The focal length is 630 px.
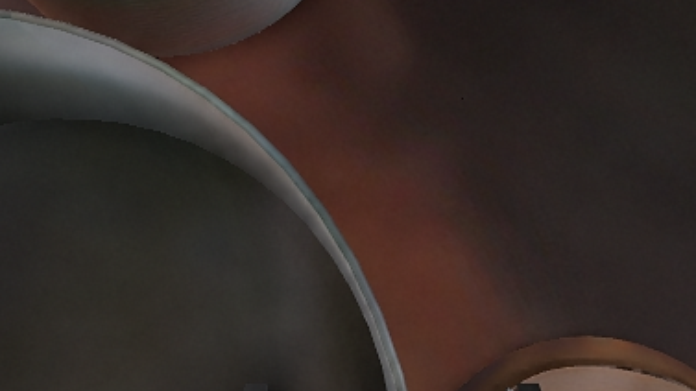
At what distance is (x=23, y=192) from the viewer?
0.465 feet

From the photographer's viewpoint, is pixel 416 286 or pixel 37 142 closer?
pixel 37 142

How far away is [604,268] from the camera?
25.1cm

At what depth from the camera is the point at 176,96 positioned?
10.9 cm

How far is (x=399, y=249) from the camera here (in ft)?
0.836

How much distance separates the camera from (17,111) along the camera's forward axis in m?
0.140

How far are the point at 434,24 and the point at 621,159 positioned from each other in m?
0.099

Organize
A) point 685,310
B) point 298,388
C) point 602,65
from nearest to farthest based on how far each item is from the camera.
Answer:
point 298,388
point 685,310
point 602,65

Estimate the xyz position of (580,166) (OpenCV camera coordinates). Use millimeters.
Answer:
(97, -12, 261)

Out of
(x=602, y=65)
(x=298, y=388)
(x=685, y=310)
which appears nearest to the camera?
(x=298, y=388)

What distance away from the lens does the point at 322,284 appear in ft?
0.445

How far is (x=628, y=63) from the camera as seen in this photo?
0.271 metres

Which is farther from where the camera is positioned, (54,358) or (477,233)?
(477,233)

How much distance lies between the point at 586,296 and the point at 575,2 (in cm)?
13.1

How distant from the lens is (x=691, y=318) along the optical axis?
0.245m

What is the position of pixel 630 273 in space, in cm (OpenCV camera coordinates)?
(11.3, 3.1, 25.0)

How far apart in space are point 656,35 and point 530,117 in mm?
70

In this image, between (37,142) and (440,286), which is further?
(440,286)

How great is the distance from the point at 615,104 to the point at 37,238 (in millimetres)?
228

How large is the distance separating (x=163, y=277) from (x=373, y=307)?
0.066 metres

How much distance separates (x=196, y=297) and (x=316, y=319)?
0.026 m

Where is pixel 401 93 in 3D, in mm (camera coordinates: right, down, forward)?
(23, -44, 271)

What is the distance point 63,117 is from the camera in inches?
5.68
